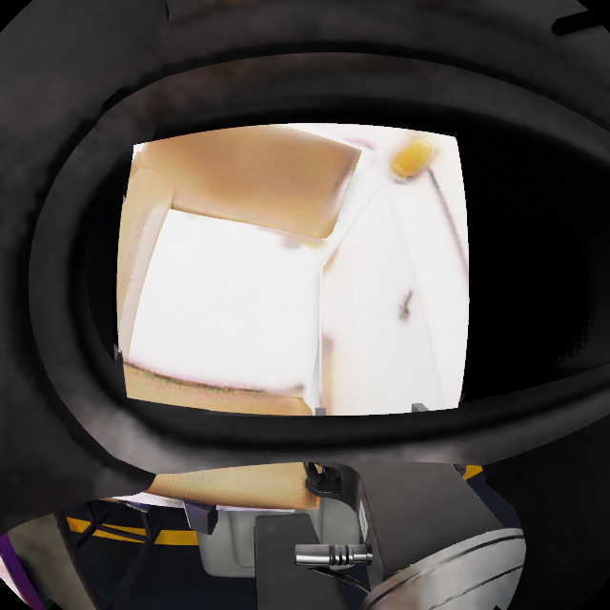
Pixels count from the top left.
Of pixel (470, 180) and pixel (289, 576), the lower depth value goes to pixel (470, 180).
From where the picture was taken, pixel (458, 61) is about 12 millimeters away.
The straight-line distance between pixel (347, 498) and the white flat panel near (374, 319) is 258 millimeters.
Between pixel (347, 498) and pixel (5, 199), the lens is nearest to pixel (5, 199).
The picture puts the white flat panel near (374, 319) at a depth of 348 millimeters.
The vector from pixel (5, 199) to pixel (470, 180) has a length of 31 millimeters.
